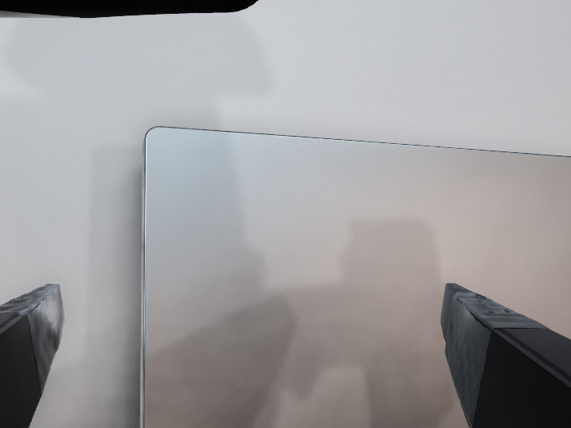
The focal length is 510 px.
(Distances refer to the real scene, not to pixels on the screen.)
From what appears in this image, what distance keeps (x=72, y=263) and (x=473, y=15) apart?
18.6 cm

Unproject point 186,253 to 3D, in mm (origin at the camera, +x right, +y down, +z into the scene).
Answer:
(-28, 11, 144)

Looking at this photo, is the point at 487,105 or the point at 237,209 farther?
the point at 487,105

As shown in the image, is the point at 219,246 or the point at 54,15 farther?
the point at 219,246

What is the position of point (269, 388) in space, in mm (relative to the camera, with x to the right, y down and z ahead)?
(-5, 50, 146)

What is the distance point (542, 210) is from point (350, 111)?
78mm

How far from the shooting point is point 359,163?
0.17 m

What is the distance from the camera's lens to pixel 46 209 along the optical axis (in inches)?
6.01

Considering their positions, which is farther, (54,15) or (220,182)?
(220,182)

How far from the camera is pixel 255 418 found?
0.14 meters

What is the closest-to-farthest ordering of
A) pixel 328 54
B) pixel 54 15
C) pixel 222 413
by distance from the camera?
pixel 54 15, pixel 222 413, pixel 328 54

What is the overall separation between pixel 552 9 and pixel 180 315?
21.3cm

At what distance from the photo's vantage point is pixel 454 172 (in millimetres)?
180

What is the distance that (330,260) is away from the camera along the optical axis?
6.24 inches

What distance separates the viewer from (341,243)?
0.16m

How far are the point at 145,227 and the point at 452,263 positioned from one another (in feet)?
0.33

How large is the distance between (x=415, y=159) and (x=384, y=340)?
0.199ft

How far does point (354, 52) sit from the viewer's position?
7.79 inches

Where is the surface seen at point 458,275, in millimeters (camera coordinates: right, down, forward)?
(58, 21, 174)

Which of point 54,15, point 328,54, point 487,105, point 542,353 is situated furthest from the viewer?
point 487,105

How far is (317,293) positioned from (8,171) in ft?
0.33

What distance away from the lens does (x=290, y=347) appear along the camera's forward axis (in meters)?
0.15

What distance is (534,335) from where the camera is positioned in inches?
3.70
